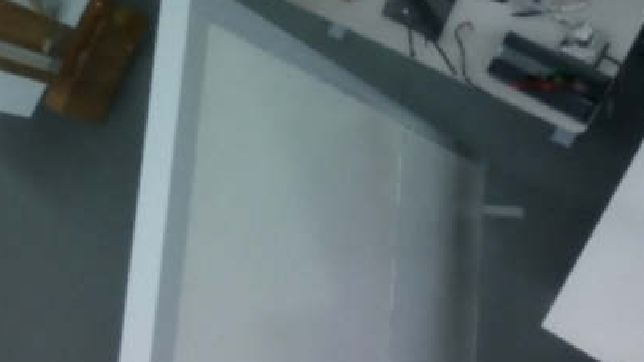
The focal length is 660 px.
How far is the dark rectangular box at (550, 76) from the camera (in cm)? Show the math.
Actual size ~ 23.9 cm
Opposite edges: (497, 50), (600, 102)
Apparent size = sqrt((600 - 497)**2 + (102 - 50)**2) = 115 px
Distance = focal length * actual size / apparent size = 660 * 23.9 / 115 = 137.2 cm
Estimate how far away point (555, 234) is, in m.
2.053
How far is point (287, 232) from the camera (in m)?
0.759
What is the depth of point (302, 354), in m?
0.804
